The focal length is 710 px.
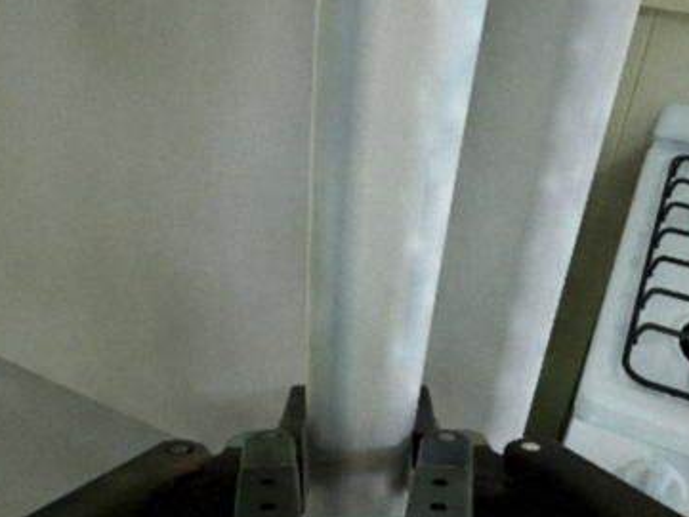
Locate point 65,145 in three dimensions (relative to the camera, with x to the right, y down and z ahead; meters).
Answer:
(-0.091, -0.037, 0.235)

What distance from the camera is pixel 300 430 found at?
0.573 feet

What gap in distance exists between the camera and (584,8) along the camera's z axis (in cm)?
13.4

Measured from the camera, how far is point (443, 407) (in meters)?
0.224

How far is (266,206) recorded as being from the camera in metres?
0.208

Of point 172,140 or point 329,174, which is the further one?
point 172,140

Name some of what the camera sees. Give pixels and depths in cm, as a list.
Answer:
- stove grate [674, 166]: 95.9 cm

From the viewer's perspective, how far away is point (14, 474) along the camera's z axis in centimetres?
56.7

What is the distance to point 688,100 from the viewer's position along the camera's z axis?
99.4 centimetres

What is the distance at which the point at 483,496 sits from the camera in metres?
0.155

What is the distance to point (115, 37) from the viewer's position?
0.642ft

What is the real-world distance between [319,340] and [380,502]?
0.054 metres

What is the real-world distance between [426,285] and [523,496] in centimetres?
5.4

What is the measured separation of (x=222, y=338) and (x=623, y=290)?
2.113 ft

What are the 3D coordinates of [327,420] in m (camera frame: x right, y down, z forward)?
(-0.004, 0.039, 0.172)

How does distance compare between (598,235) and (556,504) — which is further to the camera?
(598,235)

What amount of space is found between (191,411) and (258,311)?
8.8cm

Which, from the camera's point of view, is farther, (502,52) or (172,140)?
(172,140)
